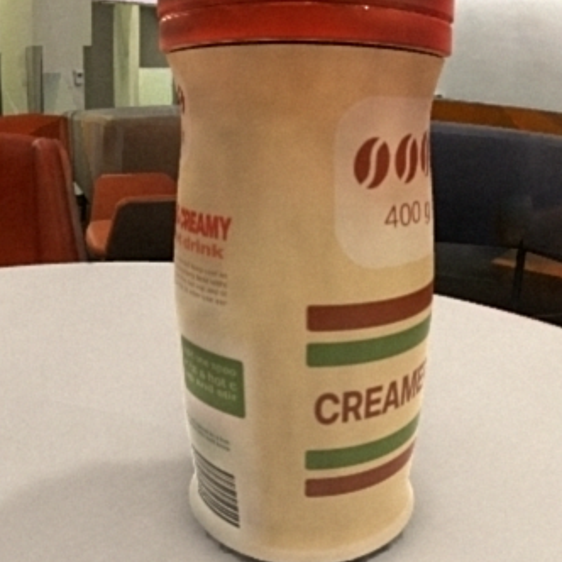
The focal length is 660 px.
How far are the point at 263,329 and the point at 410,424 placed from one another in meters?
0.053

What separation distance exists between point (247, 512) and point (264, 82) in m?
0.112

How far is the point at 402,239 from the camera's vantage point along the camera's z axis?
153mm

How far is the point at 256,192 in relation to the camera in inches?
5.73

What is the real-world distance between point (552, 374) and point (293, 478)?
19.2 centimetres

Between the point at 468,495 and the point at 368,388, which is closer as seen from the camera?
the point at 368,388

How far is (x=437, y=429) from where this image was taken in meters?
0.252

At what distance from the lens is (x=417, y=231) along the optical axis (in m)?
0.157

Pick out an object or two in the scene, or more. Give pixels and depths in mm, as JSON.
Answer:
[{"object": "creamer bottle", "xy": [332, 215], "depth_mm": 144}]

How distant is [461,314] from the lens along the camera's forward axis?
38.8 cm

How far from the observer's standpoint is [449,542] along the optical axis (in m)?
0.183

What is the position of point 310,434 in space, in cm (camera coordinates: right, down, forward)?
(0.7, 3.8, 15.8)

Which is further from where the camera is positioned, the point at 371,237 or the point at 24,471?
the point at 24,471

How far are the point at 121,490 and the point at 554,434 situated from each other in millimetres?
171

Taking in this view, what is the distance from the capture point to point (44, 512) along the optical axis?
7.76 inches

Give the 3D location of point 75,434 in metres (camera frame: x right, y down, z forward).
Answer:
(-0.083, 0.059, 0.247)

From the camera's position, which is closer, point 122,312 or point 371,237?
point 371,237

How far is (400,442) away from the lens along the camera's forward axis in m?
0.171
